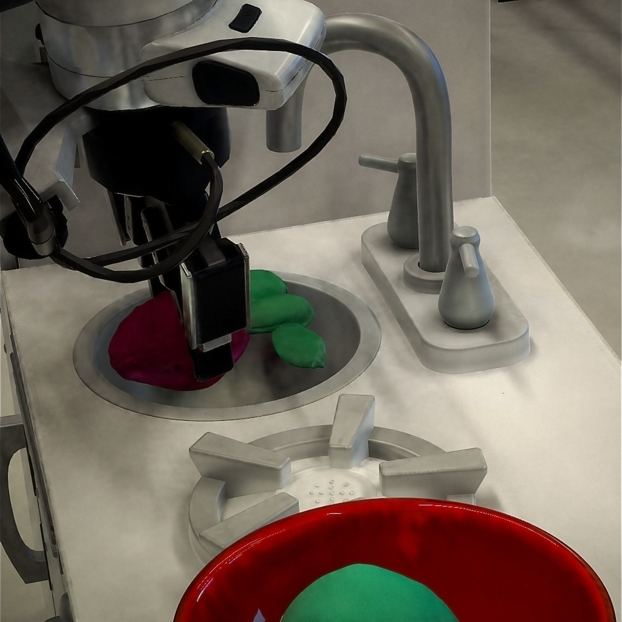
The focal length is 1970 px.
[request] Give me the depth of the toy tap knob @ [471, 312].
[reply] 101.4 centimeters from the camera.
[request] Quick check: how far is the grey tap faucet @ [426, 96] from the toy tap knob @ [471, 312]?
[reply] I get 11.4 centimeters.
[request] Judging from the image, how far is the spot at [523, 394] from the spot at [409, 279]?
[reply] 10.8 centimeters
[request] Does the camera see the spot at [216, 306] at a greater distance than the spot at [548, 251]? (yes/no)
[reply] No.
